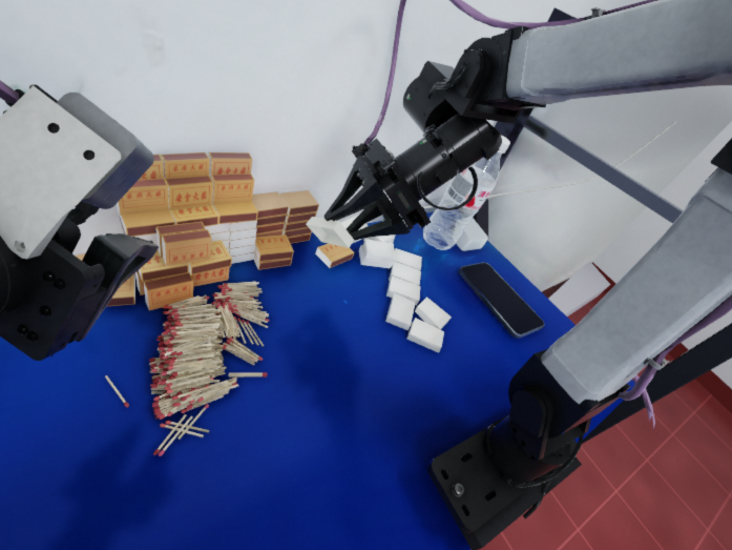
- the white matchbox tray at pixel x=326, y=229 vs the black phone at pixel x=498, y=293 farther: the black phone
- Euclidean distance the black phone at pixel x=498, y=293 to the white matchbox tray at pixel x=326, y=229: 35.5 centimetres
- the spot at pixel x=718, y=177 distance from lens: 22.5 centimetres
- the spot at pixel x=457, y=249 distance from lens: 75.0 centimetres
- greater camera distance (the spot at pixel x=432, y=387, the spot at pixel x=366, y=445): the spot at pixel x=432, y=387
